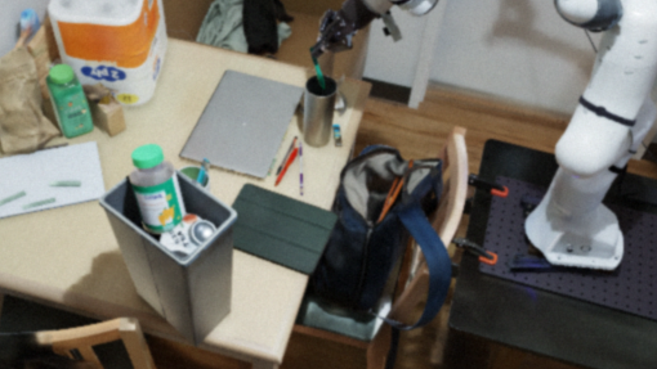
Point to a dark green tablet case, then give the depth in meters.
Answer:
(304, 233), 1.805 meters

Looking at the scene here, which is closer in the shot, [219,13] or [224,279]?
[224,279]

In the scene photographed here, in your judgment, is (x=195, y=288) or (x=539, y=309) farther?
(x=539, y=309)

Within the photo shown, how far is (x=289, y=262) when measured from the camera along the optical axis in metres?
1.748

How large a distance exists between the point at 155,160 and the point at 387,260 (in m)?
0.682

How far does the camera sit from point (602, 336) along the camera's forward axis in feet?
5.527

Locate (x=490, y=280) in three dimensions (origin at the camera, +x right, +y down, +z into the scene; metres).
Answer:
(0.371, 0.222, 1.755)

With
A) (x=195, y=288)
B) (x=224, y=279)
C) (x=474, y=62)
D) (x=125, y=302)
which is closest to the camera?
(x=195, y=288)

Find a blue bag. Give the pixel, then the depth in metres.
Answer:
[363, 234], 1.800 metres

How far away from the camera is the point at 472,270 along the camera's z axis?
1.769 metres

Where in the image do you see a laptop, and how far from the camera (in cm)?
(249,126), 200.1 cm

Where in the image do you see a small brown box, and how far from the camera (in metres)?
(112, 116), 1.922 metres

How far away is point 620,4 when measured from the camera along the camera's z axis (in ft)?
4.259

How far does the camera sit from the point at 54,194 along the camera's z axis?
1.827m

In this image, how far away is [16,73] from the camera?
1.808 m

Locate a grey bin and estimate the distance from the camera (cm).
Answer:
[175,291], 145.2 cm

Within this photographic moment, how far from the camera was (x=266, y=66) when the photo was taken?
2186 millimetres

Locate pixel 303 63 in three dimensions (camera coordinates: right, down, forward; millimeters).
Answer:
(-88, -421, 2644)

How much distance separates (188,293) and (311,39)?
1506 mm

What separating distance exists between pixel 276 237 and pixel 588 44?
5.553ft

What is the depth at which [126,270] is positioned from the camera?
1.717 meters

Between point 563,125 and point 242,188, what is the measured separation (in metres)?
1.814

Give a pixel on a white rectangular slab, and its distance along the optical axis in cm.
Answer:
(77, 176), 186.8 cm
